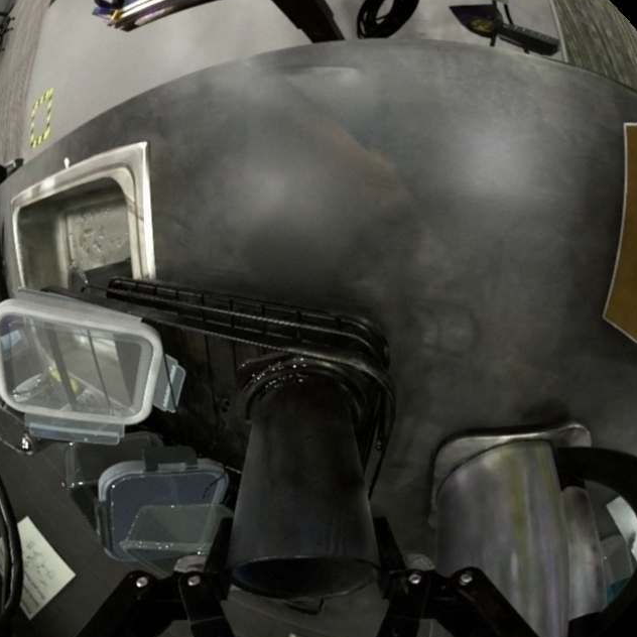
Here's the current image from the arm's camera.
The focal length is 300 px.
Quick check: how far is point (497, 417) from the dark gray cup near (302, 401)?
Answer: 7.4 in
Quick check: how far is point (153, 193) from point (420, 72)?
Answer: 10.7 in
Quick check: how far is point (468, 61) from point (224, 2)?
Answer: 60.9 in
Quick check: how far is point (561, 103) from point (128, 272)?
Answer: 23.5 in
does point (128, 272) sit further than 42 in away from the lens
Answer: no
